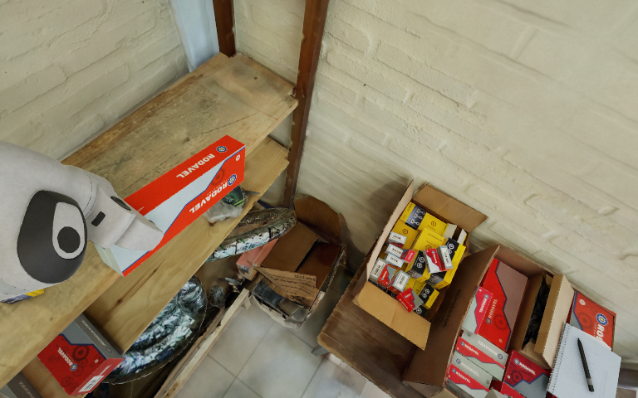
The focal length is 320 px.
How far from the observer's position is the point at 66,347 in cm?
92.7

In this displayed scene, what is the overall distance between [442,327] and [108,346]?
1047mm

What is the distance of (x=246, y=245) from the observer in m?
1.29

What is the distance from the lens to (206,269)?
1.90 m

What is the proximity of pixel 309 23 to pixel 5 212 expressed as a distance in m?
0.73

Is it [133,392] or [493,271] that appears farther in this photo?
[133,392]

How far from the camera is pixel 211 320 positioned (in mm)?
1775

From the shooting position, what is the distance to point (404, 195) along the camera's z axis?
1016 mm

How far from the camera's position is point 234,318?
1.79 m

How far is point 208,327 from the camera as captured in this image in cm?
175.6

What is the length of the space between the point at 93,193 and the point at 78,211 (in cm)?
5.8

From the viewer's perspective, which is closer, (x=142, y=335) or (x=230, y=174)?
(x=230, y=174)

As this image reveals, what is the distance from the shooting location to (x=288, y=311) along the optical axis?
158.1 centimetres

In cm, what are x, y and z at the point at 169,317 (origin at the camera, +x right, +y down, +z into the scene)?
(-75.1, 59.3, 158.8)

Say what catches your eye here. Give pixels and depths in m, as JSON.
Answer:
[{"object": "white spiral notebook", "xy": [602, 359], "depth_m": 0.891}, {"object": "silver wrapped tyre", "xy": [276, 220], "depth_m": 1.423}, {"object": "narrow brown cardboard box", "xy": [541, 358], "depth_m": 0.885}]

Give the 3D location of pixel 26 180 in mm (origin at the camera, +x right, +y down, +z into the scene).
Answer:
(-335, -21, 364)

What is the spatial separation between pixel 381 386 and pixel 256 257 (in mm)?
910
